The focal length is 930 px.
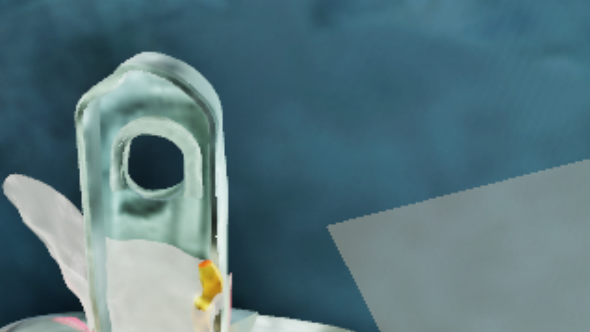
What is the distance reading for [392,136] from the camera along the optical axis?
8.59 inches

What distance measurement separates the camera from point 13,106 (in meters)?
0.22

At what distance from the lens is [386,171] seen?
221 millimetres

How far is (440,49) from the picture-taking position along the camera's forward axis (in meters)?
0.21

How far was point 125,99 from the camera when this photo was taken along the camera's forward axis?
17.8 centimetres

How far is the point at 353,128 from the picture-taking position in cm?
21.8

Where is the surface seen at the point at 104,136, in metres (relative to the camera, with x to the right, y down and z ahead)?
(-0.037, -0.006, 0.181)

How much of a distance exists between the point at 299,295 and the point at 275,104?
0.05 m

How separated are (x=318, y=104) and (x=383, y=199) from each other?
2.8 cm

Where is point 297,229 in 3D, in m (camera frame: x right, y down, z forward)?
(0.001, 0.016, 0.229)

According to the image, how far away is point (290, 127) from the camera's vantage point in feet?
0.72

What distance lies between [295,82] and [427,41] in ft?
0.10

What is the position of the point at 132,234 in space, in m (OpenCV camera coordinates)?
(-0.033, 0.014, 0.189)

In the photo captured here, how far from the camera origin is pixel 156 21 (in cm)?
21.2

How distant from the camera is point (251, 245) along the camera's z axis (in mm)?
231
